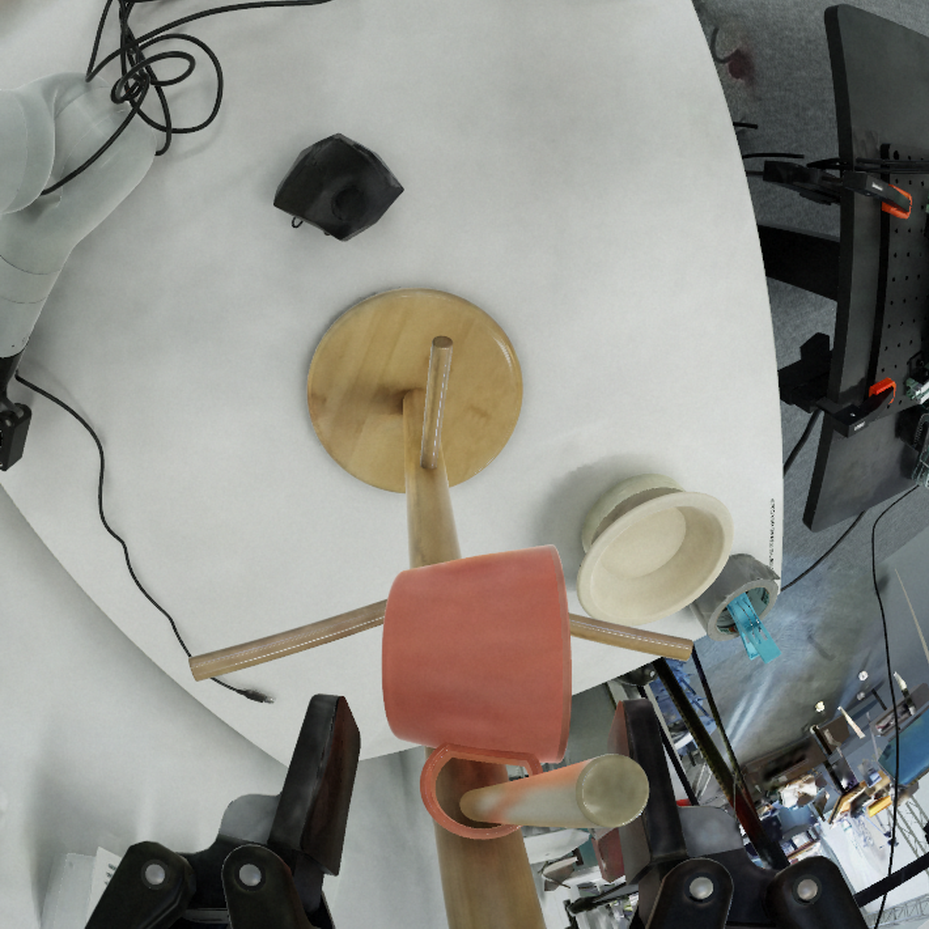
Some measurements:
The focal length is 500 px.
Q1. how far to strafe and how far to raise or lower to aim at the coral-red mug at [486, 631]
A1. The move is 0.002 meters to the right and 0.020 meters up.

Q2. How much farther forward along the tool axis is the black faceted block at [342, 172] than the fingertips?
A2. 0.229 meters in the pointing direction.

Q3. Horizontal and vertical move so the jaws point at the wooden mug tree stand at [437, 365]?
A3. Correction is 0.021 meters to the left and 0.035 meters up.

Q4. find the forward offset of the wooden mug tree stand at [437, 365] from the fingertips along the gripper's pointing direction
A4. Estimated 0.131 meters.

